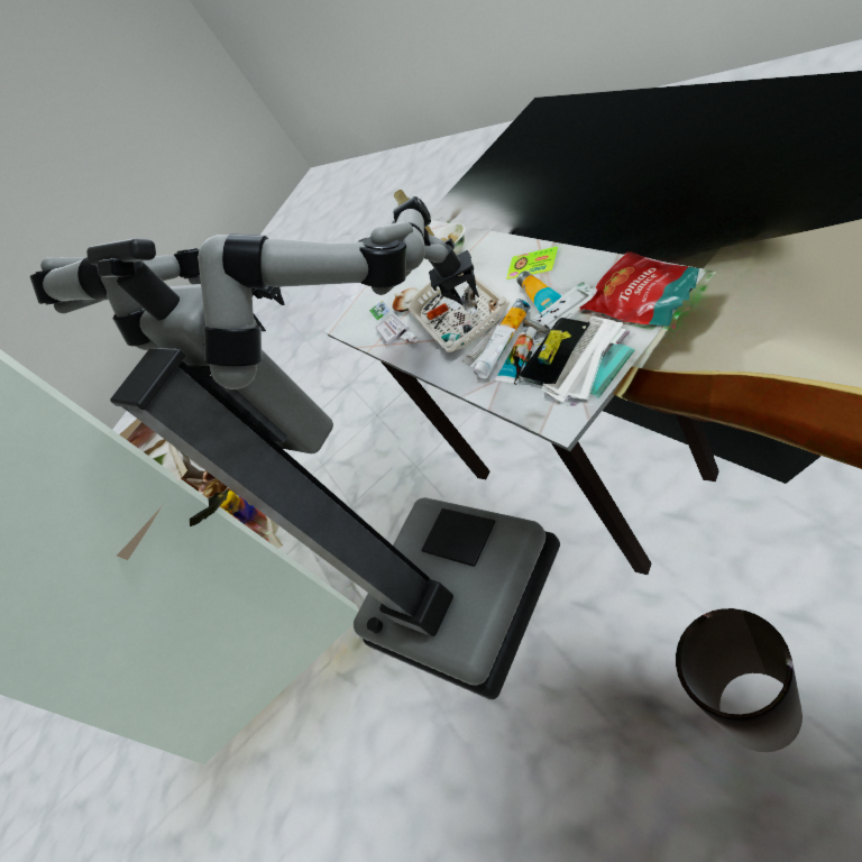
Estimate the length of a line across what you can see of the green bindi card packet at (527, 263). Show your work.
Physical span ≈ 12.0 cm
Edge pixels: (508, 268), (555, 258)
Apparent span = √((555 - 508)² + (268 - 258)²) = 48 px
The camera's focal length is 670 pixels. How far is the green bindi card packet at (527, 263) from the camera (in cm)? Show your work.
Distance from the camera = focal length × physical span / apparent span = 670 × 12.0 / 48 = 167.5 cm
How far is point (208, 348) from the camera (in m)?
1.137
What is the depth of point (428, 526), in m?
2.052
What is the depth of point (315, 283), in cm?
113.2
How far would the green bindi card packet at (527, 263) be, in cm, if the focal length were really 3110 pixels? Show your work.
Distance from the camera = focal length × physical span / apparent span = 3110 × 12.0 / 48 = 777.5 cm
